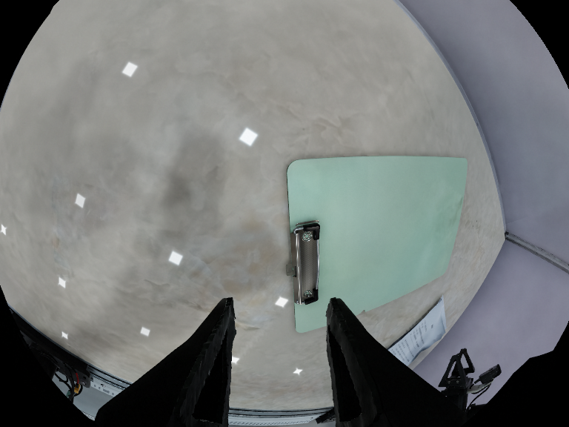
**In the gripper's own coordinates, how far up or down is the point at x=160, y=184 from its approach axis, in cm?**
The up/down move of the end effector in its own frame that lines it up with the point at x=160, y=184 is 3.2 centimeters up.

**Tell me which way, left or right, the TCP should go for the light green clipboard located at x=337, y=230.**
Confirmed: right.

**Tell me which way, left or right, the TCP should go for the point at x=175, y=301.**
Confirmed: left.

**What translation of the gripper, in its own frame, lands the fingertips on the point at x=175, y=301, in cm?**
The fingertips will meet the point at x=175, y=301 after a gripper-frame move of 11.6 centimeters left, 9.1 centimeters down and 6.7 centimeters forward.

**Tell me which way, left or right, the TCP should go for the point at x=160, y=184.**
Confirmed: left.

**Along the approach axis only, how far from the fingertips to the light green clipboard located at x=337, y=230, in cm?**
12.0 centimeters along the approach axis.

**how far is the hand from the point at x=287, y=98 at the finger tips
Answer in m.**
It measures 0.164 meters.

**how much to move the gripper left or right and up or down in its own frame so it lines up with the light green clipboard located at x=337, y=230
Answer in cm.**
The gripper should go 5.7 centimeters right and 3.2 centimeters down.

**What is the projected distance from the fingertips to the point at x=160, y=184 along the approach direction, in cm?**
It's 9.3 centimeters.

